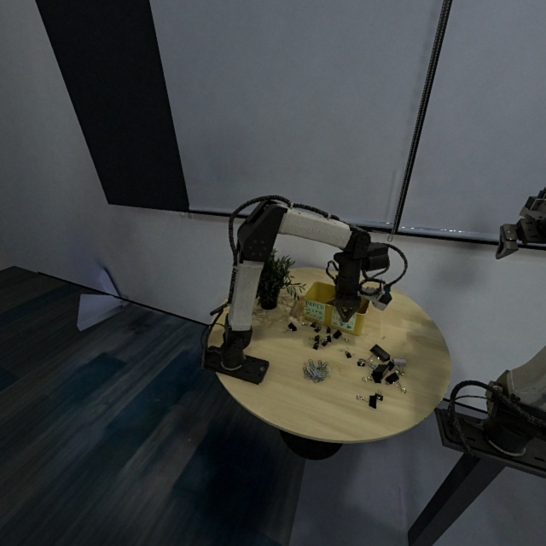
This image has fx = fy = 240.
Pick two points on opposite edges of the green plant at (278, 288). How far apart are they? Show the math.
Actual size ≈ 21.7 cm
Edge pixels: (268, 309), (292, 260)
Apparent size = sqrt((292 - 268)^2 + (309 - 260)^2) = 55 px
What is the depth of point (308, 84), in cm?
86.4
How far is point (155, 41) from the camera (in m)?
1.020
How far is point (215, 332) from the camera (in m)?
0.822
